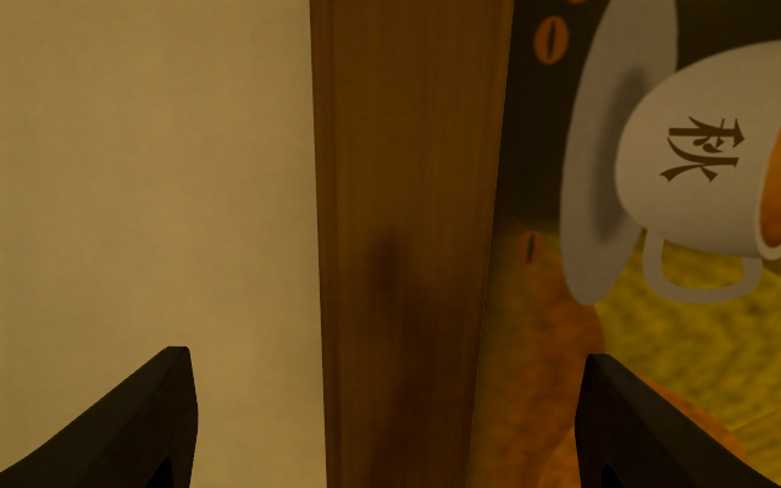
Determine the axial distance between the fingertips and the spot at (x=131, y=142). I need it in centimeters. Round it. 6cm or so.
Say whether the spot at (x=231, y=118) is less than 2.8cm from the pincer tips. no
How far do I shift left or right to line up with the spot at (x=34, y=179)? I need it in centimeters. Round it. 7cm left.
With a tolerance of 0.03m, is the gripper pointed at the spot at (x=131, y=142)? no
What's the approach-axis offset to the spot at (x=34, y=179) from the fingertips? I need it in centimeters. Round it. It's 7cm.
